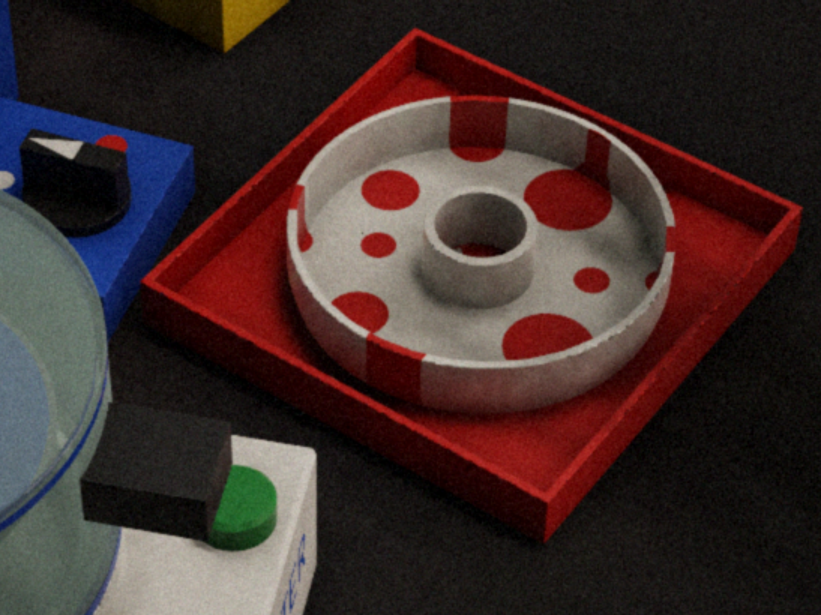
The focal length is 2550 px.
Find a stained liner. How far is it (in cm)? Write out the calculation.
Location: (559, 171)
Opposite edges: (286, 255), (673, 255)
Size in the image = 673 - 286 = 387 px
Actual size ~ 12.8 cm
Distance = focal length * actual size / size in the image = 2550 * 12.8 / 387 = 84.3 cm
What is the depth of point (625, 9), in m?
0.943
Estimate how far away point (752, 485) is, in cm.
78.7
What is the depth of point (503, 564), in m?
0.767
